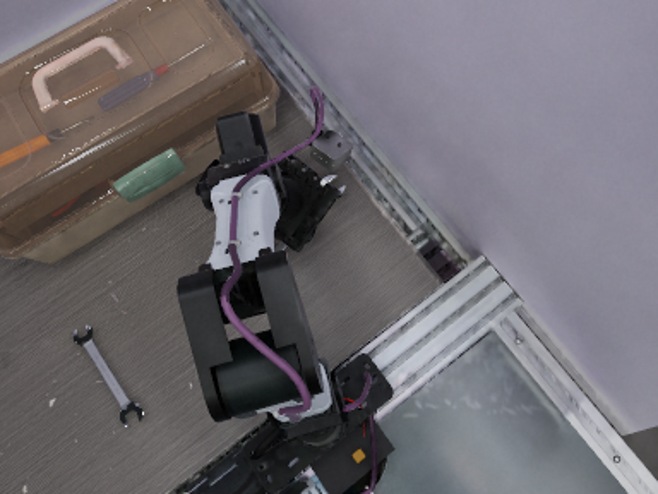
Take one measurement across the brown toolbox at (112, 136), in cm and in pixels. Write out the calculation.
Real size ≈ 26.6 cm
Edge pixels: (52, 36), (152, 203)
Size in the image = √((152 − 52)² + (203 − 36)²) = 195 px
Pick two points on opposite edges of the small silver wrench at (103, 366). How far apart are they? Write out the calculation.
Real size ≈ 12.9 cm
Edge pixels: (85, 334), (130, 413)
Size in the image = √((130 − 85)² + (413 − 334)²) = 91 px
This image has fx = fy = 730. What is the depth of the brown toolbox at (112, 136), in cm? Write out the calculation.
Depth = focal length × real size ÷ size in the image = 730 × 26.6 ÷ 195 = 99.6 cm
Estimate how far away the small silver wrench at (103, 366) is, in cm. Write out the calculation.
Depth = focal length × real size ÷ size in the image = 730 × 12.9 ÷ 91 = 103.5 cm
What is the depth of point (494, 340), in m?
1.009
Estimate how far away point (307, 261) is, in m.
1.055
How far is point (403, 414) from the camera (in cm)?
97.2
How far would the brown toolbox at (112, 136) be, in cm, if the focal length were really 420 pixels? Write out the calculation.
Depth = focal length × real size ÷ size in the image = 420 × 26.6 ÷ 195 = 57.3 cm
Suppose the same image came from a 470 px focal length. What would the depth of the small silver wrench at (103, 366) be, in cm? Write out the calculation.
Depth = focal length × real size ÷ size in the image = 470 × 12.9 ÷ 91 = 66.6 cm
